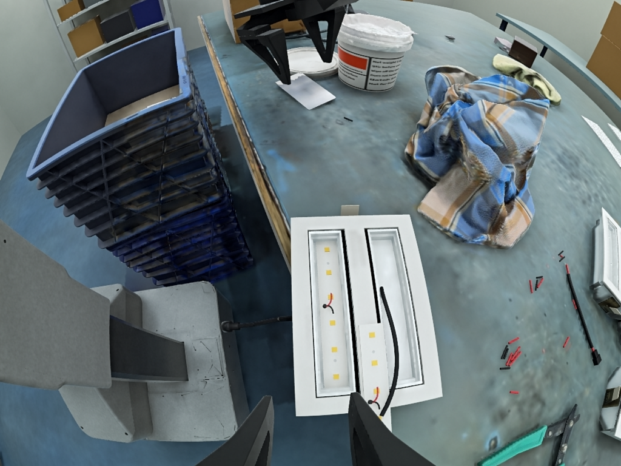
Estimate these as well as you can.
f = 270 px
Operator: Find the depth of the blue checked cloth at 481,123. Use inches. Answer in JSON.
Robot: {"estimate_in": 8.4}
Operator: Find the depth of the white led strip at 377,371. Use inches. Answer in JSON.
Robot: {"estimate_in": 6.4}
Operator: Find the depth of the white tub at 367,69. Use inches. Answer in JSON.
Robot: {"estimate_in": 14.0}
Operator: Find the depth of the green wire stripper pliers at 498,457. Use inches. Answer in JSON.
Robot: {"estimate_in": 5.5}
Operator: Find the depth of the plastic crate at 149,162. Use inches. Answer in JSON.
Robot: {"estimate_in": 20.0}
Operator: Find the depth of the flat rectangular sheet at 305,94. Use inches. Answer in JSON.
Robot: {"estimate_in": 14.7}
